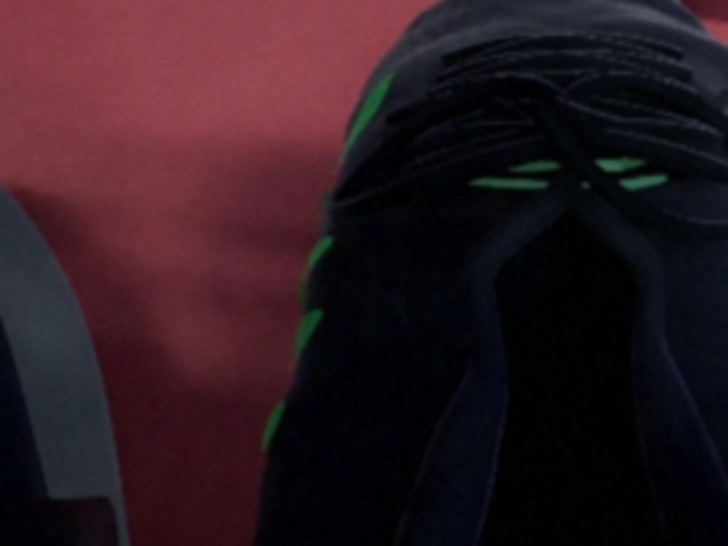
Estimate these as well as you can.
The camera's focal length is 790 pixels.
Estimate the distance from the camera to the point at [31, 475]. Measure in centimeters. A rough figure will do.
Roughly 13 cm.
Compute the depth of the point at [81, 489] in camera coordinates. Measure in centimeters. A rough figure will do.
Its depth is about 14 cm.
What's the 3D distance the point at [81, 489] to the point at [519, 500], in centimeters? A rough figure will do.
They're about 7 cm apart.
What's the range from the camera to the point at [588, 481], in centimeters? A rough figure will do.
Around 12 cm.
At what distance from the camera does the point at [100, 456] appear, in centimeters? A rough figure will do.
Roughly 15 cm from the viewpoint.
